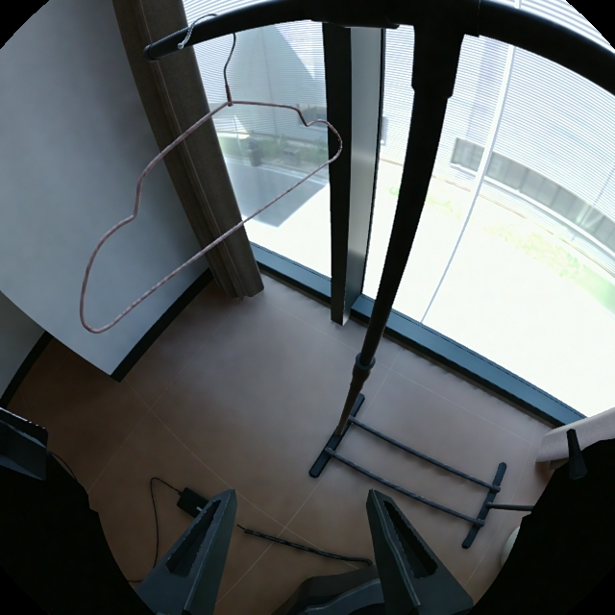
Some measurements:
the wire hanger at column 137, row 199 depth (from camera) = 17.2 centimeters
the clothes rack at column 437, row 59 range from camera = 8.1 centimeters
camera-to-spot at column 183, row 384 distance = 112.2 centimeters
